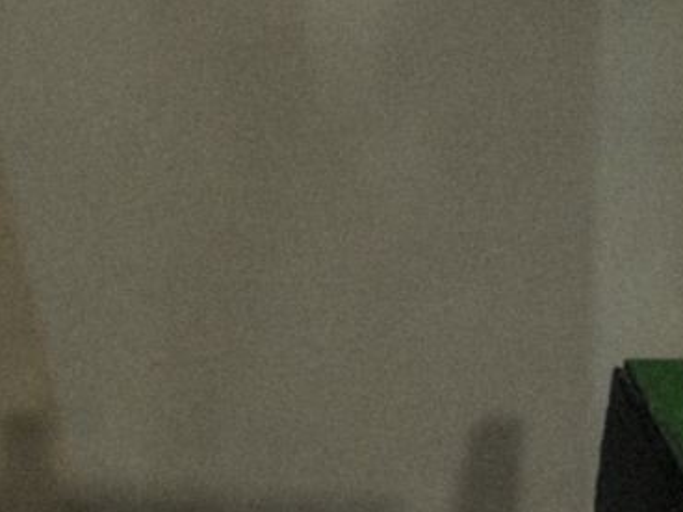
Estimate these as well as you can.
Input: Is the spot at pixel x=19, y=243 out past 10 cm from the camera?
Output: yes
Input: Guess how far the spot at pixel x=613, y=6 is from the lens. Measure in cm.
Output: 14.7
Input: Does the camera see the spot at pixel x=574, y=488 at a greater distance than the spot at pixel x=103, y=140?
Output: yes
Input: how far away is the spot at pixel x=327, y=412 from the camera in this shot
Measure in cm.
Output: 17.4
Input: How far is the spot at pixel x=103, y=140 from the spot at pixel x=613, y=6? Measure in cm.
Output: 8.0
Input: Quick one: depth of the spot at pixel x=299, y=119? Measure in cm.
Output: 15.3
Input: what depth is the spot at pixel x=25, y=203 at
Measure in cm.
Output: 15.6
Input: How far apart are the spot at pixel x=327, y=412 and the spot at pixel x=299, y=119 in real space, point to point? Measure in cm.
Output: 5.3
